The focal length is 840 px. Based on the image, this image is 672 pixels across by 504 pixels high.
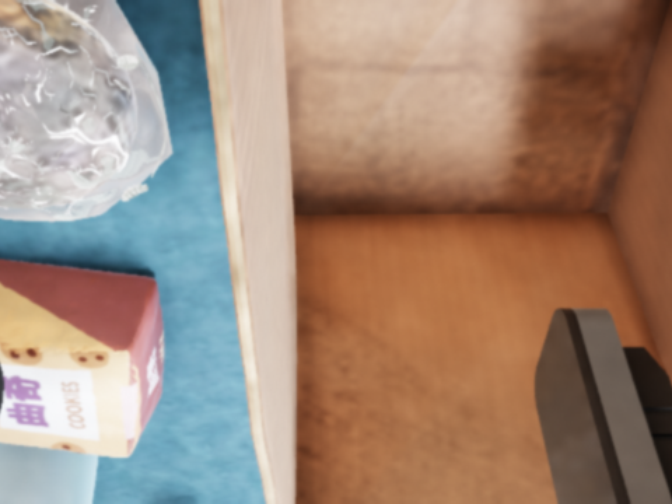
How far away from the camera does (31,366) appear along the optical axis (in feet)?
1.132

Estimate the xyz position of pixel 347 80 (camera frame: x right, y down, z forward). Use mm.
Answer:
(4, -61, 298)

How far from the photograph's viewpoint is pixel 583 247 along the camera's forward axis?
0.333 meters

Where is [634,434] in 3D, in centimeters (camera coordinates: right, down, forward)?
(3.7, 2.3, 10.7)

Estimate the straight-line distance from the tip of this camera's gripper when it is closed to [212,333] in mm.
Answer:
274

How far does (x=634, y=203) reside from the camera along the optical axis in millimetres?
316

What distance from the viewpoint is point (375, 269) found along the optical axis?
32.2cm

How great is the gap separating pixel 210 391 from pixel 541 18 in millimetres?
251

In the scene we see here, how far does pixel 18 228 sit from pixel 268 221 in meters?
0.203

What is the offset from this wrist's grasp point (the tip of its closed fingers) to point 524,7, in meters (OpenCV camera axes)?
(0.073, -0.090, 0.146)

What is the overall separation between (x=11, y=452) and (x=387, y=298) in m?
0.227

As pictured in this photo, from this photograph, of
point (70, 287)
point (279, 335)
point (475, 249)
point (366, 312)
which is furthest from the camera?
point (70, 287)

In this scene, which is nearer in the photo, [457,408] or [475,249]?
[457,408]

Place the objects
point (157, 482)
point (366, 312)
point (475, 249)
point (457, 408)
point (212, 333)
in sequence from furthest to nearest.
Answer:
point (157, 482), point (212, 333), point (475, 249), point (366, 312), point (457, 408)

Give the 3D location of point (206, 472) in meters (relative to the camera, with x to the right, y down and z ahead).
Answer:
(-0.076, 0.129, 0.493)

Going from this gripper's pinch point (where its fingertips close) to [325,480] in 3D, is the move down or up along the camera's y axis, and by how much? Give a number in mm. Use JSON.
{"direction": "down", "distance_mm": 61}

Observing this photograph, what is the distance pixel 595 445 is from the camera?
0.108 meters

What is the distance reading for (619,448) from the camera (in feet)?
0.346

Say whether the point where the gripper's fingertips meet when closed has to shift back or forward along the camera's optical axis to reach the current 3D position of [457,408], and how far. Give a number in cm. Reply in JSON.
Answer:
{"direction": "forward", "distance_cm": 14.5}

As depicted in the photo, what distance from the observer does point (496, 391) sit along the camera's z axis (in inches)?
11.17

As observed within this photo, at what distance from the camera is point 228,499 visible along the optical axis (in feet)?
1.691

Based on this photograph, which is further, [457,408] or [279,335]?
[457,408]

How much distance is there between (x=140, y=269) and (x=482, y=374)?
0.529ft

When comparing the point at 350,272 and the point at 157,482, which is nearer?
the point at 350,272

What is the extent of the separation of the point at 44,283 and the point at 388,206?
0.149 m

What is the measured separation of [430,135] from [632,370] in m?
0.207

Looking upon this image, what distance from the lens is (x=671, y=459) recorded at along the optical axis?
0.109 metres
